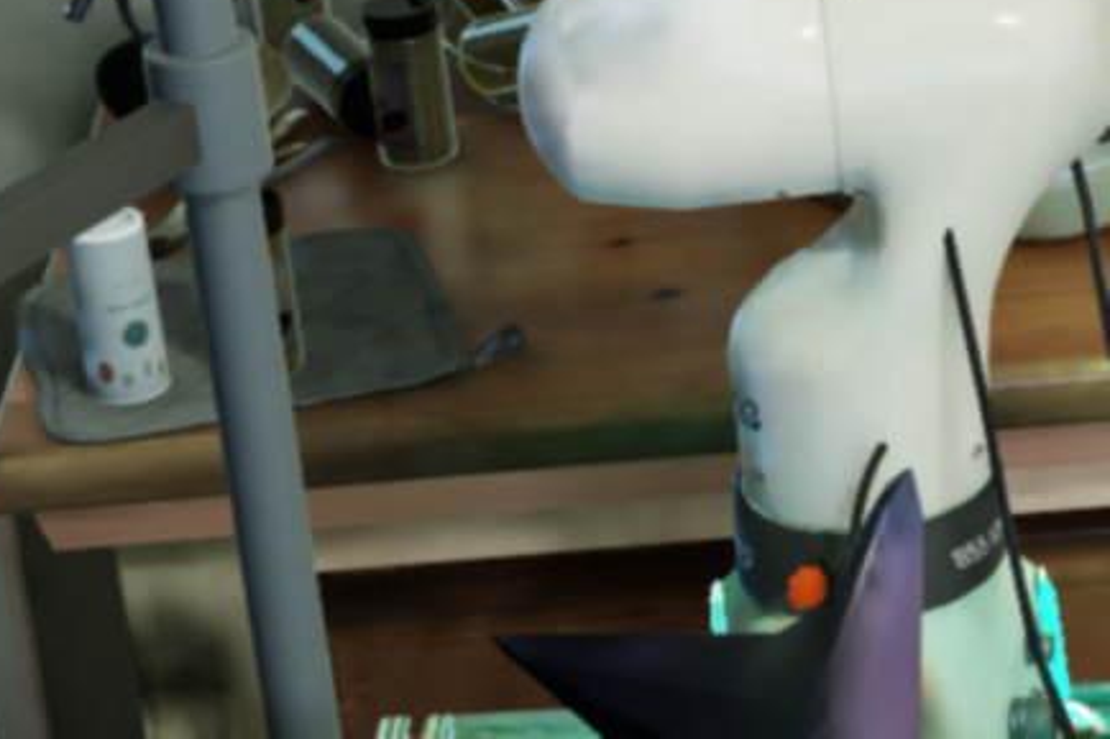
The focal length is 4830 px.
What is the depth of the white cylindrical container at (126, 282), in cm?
244.6
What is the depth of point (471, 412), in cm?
237.1
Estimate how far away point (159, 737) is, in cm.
249.8
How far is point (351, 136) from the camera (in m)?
2.737
